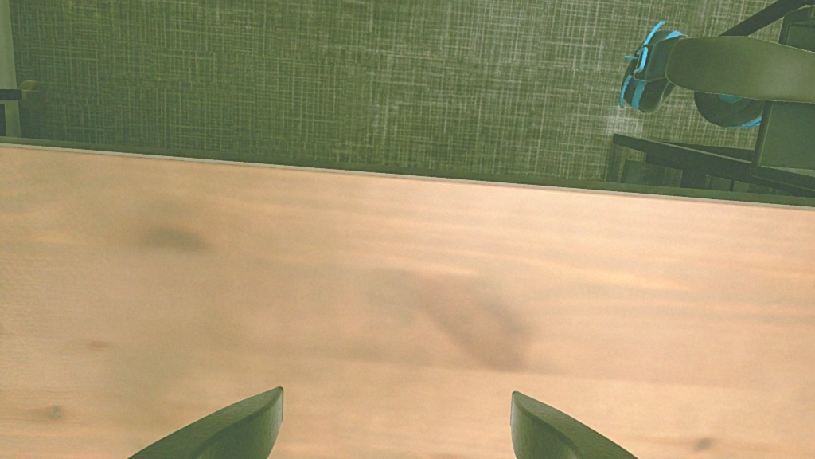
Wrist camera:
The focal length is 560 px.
Determine whether pixel (805, 140) is within 45 centimetres of the end-effector fingertips. Answer in JSON.
=> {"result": true}
How far forward is pixel (681, 351), measured from the fingertips along where the gripper points? Give it in cm. Answer in JSON.
=> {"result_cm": 6.1}
how far to pixel (290, 361) from gripper tips in each direction
Give it in cm. Answer in JSON. Use signs: + is right and up and forward.
=> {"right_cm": -4.6, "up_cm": 0.0, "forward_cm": 6.1}
Which way to pixel (681, 351) from the tool tip, left or right? Answer in JSON.
=> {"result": "right"}
